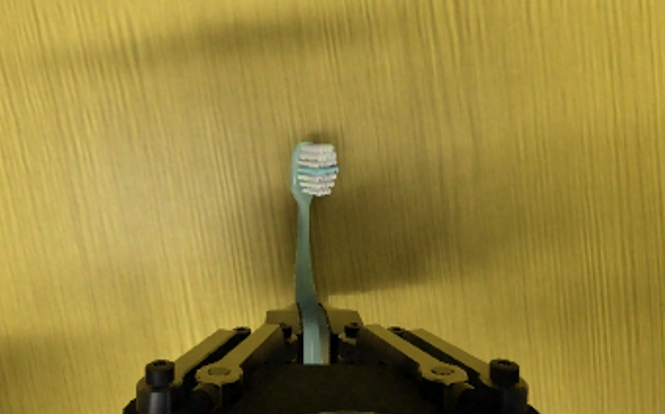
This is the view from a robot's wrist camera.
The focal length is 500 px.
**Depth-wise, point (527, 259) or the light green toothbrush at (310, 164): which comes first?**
The light green toothbrush at (310, 164)

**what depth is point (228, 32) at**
8.7 inches

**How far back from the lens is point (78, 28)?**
8.5 inches

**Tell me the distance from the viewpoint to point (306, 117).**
9.1 inches

